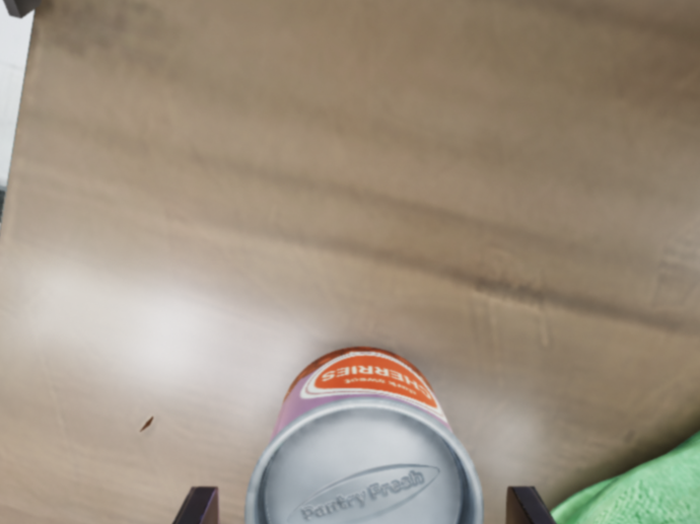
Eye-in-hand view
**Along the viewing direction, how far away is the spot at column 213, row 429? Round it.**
0.19 metres.

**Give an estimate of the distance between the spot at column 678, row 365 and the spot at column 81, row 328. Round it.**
0.23 metres.

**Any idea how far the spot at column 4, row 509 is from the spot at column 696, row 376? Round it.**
0.27 metres.

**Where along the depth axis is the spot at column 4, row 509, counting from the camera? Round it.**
0.19 metres.

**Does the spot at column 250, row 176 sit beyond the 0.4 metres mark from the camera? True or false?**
False.

